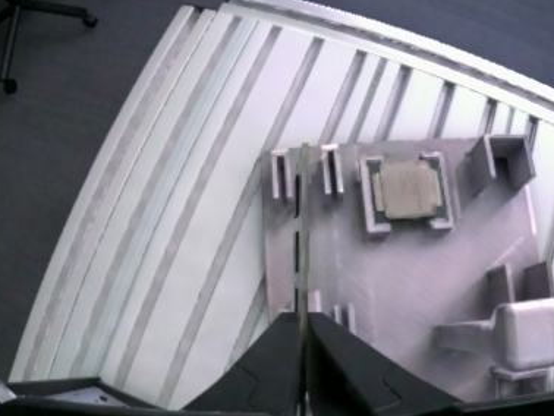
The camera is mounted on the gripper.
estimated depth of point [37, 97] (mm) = 1389
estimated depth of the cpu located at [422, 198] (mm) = 313
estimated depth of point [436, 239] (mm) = 318
